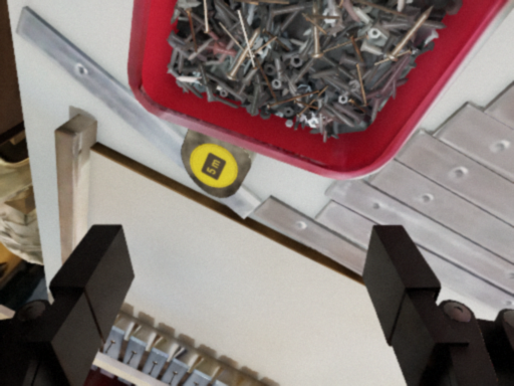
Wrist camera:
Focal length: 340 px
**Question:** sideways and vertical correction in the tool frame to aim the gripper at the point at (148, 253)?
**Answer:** 13.7 cm left and 23.3 cm down.

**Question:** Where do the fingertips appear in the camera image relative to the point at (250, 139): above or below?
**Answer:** Below.

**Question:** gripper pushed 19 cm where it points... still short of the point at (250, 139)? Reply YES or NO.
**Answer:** NO.

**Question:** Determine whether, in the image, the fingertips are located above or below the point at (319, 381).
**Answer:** Above.

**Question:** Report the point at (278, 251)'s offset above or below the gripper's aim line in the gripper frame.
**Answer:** 18.0 cm down.

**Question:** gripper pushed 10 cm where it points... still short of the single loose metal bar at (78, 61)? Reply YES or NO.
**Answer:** YES.

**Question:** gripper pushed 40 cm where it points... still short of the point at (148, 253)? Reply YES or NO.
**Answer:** NO.

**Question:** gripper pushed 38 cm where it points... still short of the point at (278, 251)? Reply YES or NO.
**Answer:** NO.

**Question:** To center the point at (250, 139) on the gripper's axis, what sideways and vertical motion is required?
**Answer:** 0.2 cm left and 2.3 cm down.

